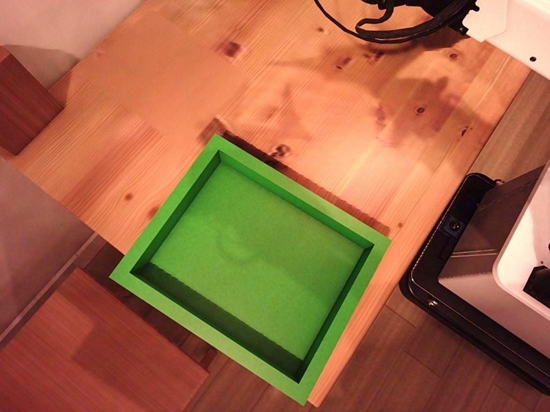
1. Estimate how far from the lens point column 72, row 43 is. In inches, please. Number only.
28.2
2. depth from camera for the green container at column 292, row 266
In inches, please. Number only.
25.6
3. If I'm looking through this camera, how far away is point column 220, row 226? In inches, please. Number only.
26.0
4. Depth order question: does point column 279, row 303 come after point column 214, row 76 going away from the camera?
No.
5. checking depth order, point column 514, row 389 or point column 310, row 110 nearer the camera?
point column 310, row 110
